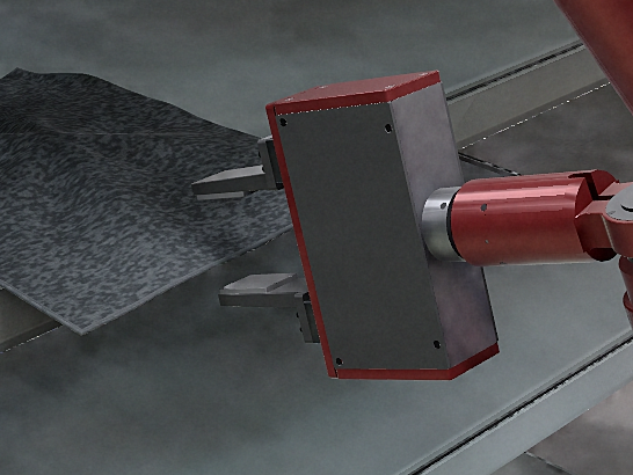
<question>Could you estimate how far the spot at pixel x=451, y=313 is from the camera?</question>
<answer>97.3 centimetres</answer>
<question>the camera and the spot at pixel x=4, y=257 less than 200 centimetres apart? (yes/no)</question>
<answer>Yes</answer>
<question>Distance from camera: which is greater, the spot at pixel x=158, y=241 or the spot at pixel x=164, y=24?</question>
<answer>The spot at pixel x=164, y=24</answer>
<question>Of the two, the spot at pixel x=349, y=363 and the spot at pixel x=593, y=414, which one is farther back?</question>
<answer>The spot at pixel x=593, y=414</answer>
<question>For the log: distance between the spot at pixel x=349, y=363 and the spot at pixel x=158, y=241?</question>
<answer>13.2 centimetres</answer>
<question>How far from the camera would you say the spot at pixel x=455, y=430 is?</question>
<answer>151.0 centimetres</answer>
